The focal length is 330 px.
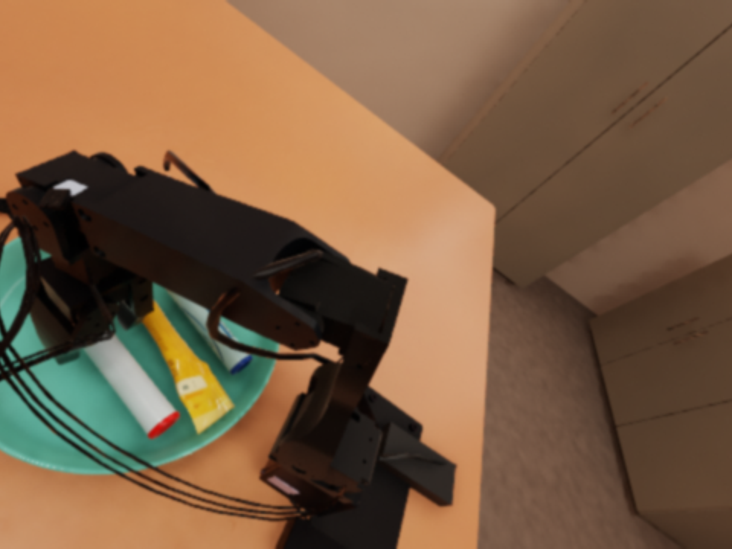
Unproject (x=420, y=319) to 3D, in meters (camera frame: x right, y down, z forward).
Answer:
(0.064, 0.057, 0.423)

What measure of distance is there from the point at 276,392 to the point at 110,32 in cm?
53.1

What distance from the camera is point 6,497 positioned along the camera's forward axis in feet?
0.52

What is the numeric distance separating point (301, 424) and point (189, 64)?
1.820 feet

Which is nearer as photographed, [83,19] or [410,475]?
[410,475]

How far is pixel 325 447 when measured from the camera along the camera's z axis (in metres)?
0.14

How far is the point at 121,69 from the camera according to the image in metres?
0.39

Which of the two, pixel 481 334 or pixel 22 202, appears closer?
pixel 22 202

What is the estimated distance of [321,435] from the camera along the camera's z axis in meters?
0.14

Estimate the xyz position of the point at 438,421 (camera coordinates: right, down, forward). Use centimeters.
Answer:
(7.1, 15.0, 34.8)

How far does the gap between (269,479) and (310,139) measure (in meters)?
0.48

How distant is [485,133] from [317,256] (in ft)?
6.14

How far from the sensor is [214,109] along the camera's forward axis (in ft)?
1.46

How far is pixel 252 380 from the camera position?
0.23m

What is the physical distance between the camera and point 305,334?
101 millimetres

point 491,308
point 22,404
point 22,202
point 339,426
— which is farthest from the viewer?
point 491,308

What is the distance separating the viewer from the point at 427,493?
287mm

